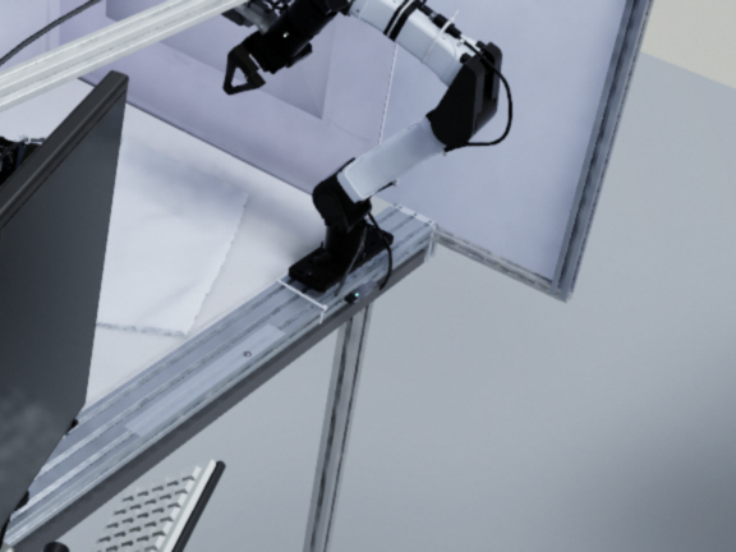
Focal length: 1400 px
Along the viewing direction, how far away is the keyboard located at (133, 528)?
About 1.21 m.
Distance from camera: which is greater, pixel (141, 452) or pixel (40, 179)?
My answer is pixel (141, 452).
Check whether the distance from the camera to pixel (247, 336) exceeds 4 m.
no
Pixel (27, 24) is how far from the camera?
It's about 2.52 m away.
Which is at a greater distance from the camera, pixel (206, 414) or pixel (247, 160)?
I'd go with pixel (247, 160).
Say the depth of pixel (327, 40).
Roughly 2.24 m from the viewpoint.
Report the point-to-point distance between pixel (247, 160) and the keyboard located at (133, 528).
Around 1.30 m.
